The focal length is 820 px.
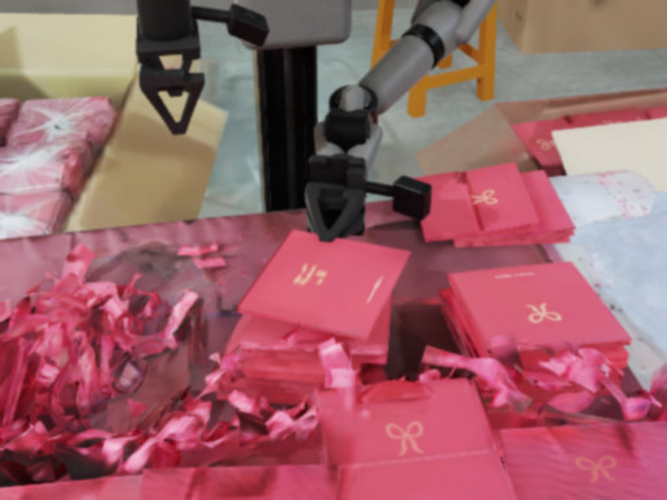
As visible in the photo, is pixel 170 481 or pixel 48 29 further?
pixel 48 29

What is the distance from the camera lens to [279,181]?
1.519 metres

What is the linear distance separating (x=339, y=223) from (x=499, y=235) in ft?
0.765

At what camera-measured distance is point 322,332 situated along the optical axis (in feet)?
2.623

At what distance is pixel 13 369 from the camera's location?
0.820 m

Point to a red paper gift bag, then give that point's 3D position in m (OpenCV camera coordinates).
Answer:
(285, 285), at (-0.049, 0.037, 0.839)

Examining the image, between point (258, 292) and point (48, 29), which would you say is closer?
point (258, 292)

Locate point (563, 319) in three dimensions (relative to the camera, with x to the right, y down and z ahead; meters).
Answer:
(0.233, 0.071, 0.834)

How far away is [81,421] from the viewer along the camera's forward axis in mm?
801

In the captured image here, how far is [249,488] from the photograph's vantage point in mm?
631

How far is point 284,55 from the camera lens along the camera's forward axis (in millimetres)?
1356

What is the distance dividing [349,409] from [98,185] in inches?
30.60

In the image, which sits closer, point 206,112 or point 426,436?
point 426,436

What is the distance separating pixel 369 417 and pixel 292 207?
887 millimetres

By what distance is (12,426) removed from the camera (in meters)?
0.690

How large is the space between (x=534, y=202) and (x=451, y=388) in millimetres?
440

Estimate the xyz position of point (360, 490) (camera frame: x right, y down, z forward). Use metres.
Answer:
(0.021, 0.188, 0.643)

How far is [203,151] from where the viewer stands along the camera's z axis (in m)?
1.531
